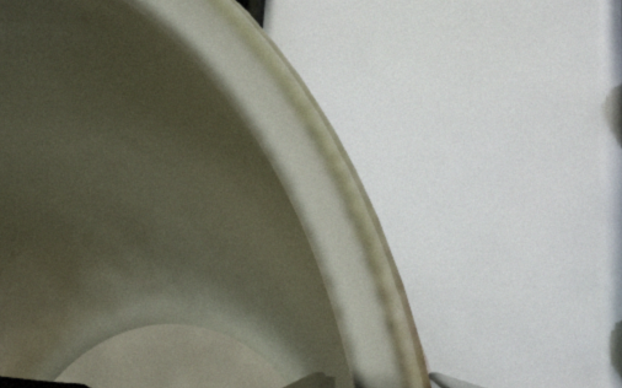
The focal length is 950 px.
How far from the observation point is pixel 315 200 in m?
0.09

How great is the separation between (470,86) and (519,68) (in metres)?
0.01

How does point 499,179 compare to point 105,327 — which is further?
point 499,179

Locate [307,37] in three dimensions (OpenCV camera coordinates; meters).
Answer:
(-0.001, -0.045, 0.270)

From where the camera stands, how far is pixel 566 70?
24.0 centimetres

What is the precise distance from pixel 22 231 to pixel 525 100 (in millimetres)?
127

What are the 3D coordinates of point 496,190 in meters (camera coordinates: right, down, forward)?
(0.047, -0.001, 0.238)

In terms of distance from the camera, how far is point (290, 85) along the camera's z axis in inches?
3.69

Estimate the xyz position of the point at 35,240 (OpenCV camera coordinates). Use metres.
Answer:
(-0.058, 0.010, 0.202)

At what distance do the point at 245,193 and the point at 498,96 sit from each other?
96mm

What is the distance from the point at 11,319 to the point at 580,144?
0.14 meters

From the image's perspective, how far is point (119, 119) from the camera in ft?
0.58

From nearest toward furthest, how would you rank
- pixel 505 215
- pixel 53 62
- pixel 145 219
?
pixel 53 62
pixel 145 219
pixel 505 215

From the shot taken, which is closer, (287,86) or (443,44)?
(287,86)

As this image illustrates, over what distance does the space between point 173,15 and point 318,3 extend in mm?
173

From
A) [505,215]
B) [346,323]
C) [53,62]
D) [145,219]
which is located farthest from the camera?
[505,215]

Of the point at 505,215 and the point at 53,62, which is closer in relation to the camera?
the point at 53,62

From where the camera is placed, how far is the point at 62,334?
0.21 m

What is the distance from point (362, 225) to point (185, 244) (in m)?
0.11

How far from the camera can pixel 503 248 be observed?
9.18 inches

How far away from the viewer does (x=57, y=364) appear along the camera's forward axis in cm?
20.9

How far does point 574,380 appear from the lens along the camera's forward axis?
0.22 meters

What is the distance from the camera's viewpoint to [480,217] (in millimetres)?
237
